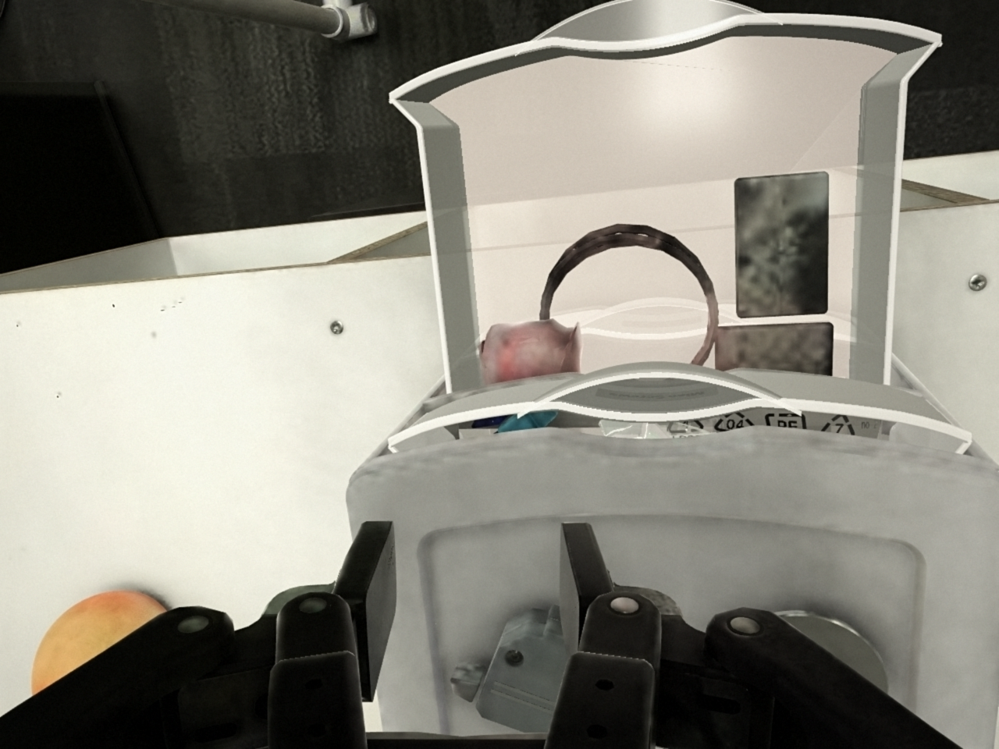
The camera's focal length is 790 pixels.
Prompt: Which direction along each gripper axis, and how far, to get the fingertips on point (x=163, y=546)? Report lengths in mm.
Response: left by 196 mm, down by 121 mm, forward by 274 mm

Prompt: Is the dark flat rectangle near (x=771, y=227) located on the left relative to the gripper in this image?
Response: no

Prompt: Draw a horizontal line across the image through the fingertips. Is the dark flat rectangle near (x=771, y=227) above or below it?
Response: above

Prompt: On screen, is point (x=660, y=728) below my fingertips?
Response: yes

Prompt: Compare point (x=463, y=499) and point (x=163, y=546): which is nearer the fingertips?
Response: point (x=463, y=499)

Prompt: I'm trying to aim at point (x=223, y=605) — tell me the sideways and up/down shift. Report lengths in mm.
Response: left by 162 mm, down by 157 mm

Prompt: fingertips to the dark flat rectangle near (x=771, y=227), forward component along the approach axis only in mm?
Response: around 125 mm

